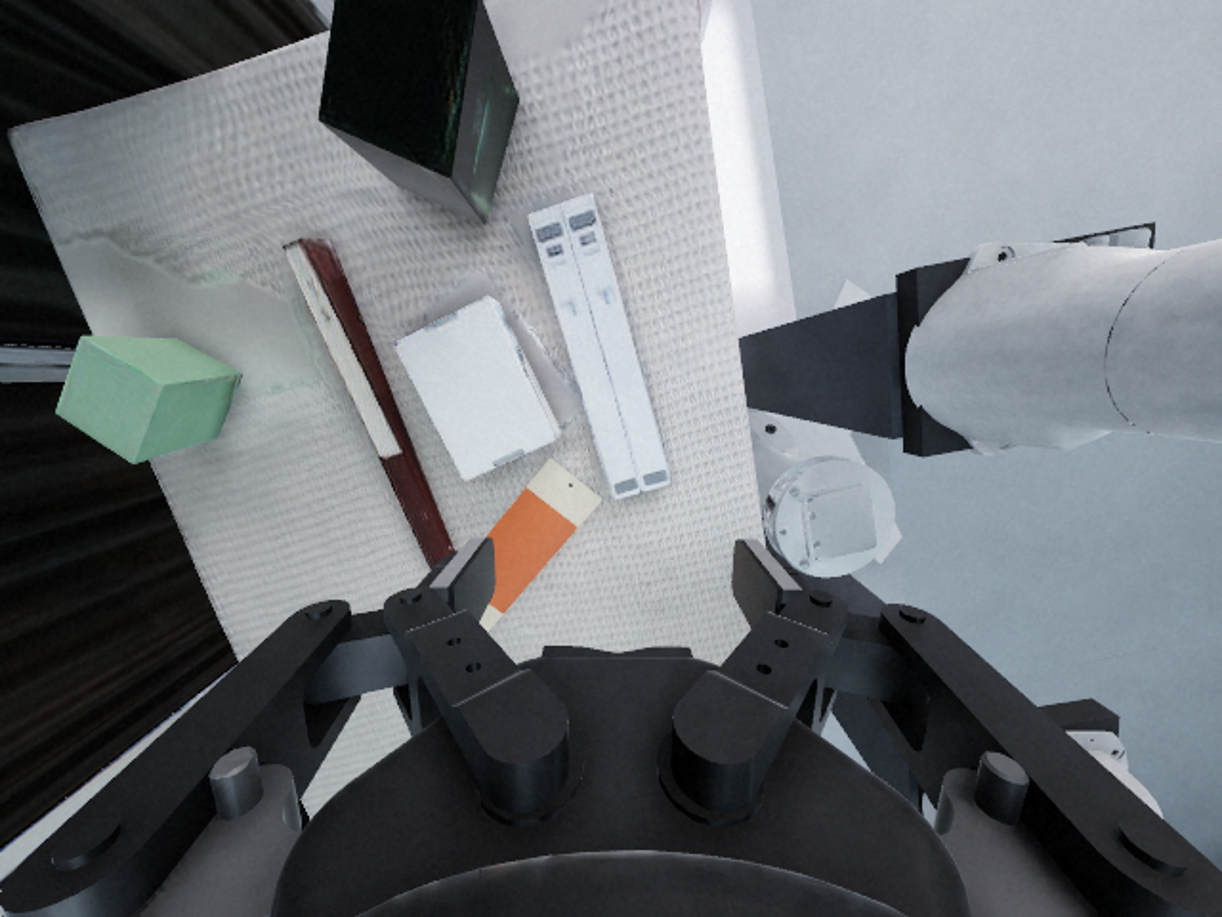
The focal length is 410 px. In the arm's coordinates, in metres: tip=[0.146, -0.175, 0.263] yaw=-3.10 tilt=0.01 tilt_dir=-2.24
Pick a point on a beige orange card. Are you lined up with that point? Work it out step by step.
Beige orange card: at (526, 526)
Spot straight below the gripper: (609, 446)
Error right in the image ≈ -0.086 m
Error up in the image ≈ -0.085 m
Image right, in the arm's axes = (cos(yaw), sin(yaw)) = (cos(-3.10), sin(-3.10)) = (-0.999, -0.042)
Image up, in the arm's axes = (-sin(yaw), cos(yaw)) = (0.042, -0.999)
Move = error right · image right + error up · image up = -0.086 · (-0.999, -0.042) + (-0.085) · (0.042, -0.999) = (0.082, 0.089) m
Goal = tip + move = (0.146, -0.175) + (0.082, 0.089) = (0.228, -0.086) m
Length of the move = √(0.082² + 0.089²) = 0.121 m
Lined up (within 0.02 m)? 0.121 ≥ 0.02, so no
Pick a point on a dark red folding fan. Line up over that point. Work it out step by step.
Dark red folding fan: at (352, 354)
Spot straight below the gripper: (609, 446)
Error right in the image ≈ -0.232 m
Error up in the image ≈ 0.085 m
Image right, in the arm's axes = (cos(yaw), sin(yaw)) = (cos(-3.10), sin(-3.10)) = (-0.999, -0.042)
Image up, in the arm's axes = (-sin(yaw), cos(yaw)) = (0.042, -0.999)
Move = error right · image right + error up · image up = -0.232 · (-0.999, -0.042) + 0.085 · (0.042, -0.999) = (0.235, -0.075) m
Goal = tip + move = (0.146, -0.175) + (0.235, -0.075) = (0.381, -0.250) m
Length of the move = √(0.235² + (-0.075)²) = 0.247 m
Lined up already (within 0.02 m)? 0.247 ≥ 0.02, so no
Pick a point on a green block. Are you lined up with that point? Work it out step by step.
Green block: at (178, 411)
Spot straight below the gripper: (609, 446)
Error right in the image ≈ -0.365 m
Error up in the image ≈ 0.035 m
Image right, in the arm's axes = (cos(yaw), sin(yaw)) = (cos(-3.10), sin(-3.10)) = (-0.999, -0.042)
Image up, in the arm's axes = (-sin(yaw), cos(yaw)) = (0.042, -0.999)
Move = error right · image right + error up · image up = -0.365 · (-0.999, -0.042) + 0.035 · (0.042, -0.999) = (0.366, -0.020) m
Goal = tip + move = (0.146, -0.175) + (0.366, -0.020) = (0.512, -0.195) m
Length of the move = √(0.366² + (-0.020)²) = 0.367 m
Lined up (within 0.02 m)? 0.367 ≥ 0.02, so no
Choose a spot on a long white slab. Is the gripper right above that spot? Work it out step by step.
Long white slab: at (587, 321)
Spot straight below the gripper: (609, 446)
Error right in the image ≈ -0.021 m
Error up in the image ≈ 0.114 m
Image right, in the arm's axes = (cos(yaw), sin(yaw)) = (cos(-3.10), sin(-3.10)) = (-0.999, -0.042)
Image up, in the arm's axes = (-sin(yaw), cos(yaw)) = (0.042, -0.999)
Move = error right · image right + error up · image up = -0.021 · (-0.999, -0.042) + 0.114 · (0.042, -0.999) = (0.026, -0.113) m
Goal = tip + move = (0.146, -0.175) + (0.026, -0.113) = (0.172, -0.288) m
Length of the move = √(0.026² + (-0.113)²) = 0.116 m
Lined up (within 0.02 m)? 0.116 ≥ 0.02, so no
